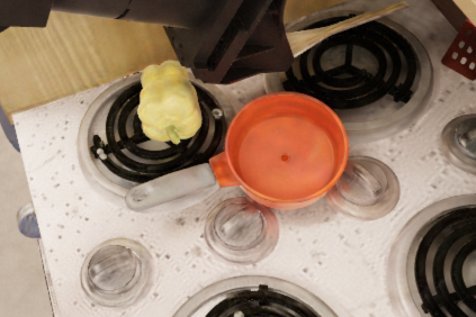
Not the length, the width: how wide is the stove knob seen at (102,270)?
(A) 2.1 centimetres
(B) 6.3 centimetres
(C) 10.9 centimetres
(D) 3.6 centimetres
Answer: D
distance camera the yellow bell pepper
(A) 97.4 centimetres
(B) 24.0 centimetres
(C) 48.3 centimetres
(D) 11.9 centimetres
Answer: C
Tell me the distance from the viewpoint to the wooden slotted spatula.
(A) 50.7 centimetres
(B) 105.5 centimetres
Answer: A
